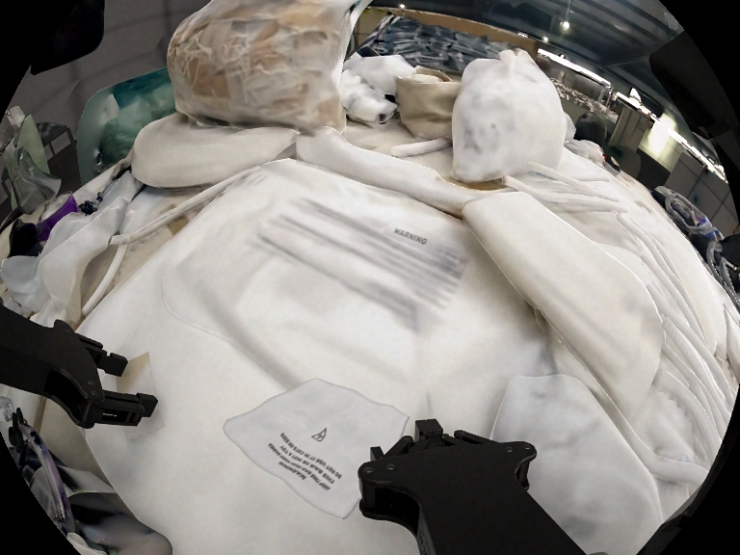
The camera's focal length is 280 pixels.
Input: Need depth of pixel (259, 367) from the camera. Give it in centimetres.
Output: 19.9 centimetres
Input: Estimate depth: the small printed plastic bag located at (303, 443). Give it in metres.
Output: 0.160 metres
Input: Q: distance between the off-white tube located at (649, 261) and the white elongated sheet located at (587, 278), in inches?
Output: 8.4 inches
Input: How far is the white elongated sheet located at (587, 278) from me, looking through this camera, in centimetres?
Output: 21.6 centimetres
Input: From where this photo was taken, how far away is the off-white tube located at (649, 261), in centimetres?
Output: 26.3 centimetres
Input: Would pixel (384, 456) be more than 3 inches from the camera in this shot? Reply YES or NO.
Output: YES
